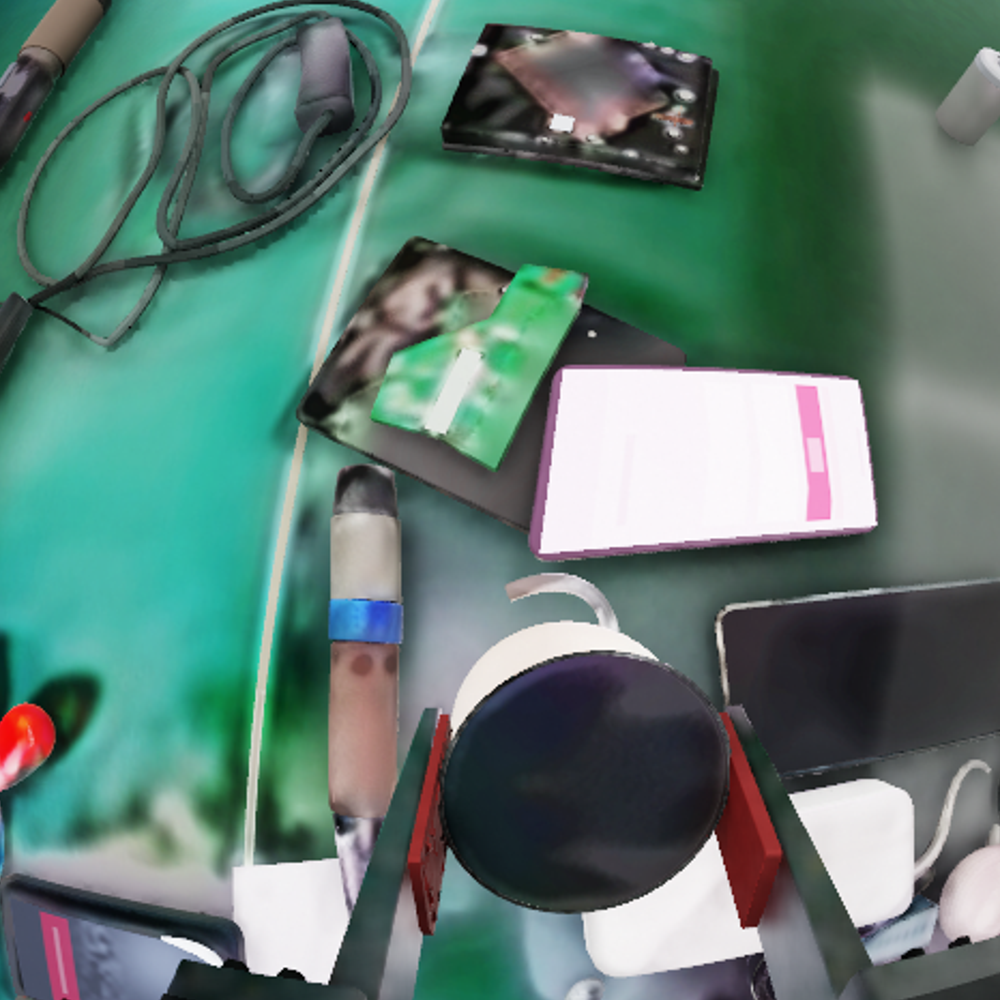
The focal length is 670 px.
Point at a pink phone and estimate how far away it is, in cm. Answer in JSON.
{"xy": [754, 434], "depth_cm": 27.1}
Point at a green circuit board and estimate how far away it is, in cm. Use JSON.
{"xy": [453, 376], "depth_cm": 26.8}
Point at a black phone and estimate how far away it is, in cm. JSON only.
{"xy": [930, 651], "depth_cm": 27.4}
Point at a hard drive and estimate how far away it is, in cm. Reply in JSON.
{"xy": [541, 93], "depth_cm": 29.2}
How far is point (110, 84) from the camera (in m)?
0.31
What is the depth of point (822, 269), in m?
0.30
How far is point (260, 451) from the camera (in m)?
0.29
